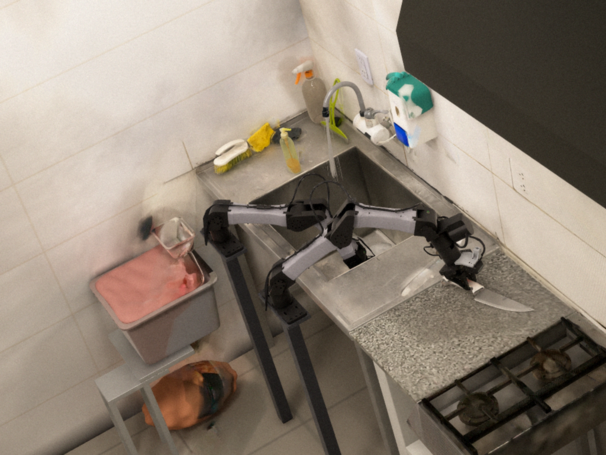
**Question:** Could you estimate how far the grey tub near (181,312) is from the camera?
**Answer:** around 4.84 m

**Question:** Out of the white scrub brush near (228,161) and the white handled large knife near (495,301), which one is the farther away?
**Answer:** the white scrub brush

**Question:** Is point (487,239) farther from the camera than point (454,2), or is it the other way around?
**Answer:** point (487,239)

**Question:** For this image, determine the depth of the stove pan grate near (599,359).
**Answer:** around 3.82 m

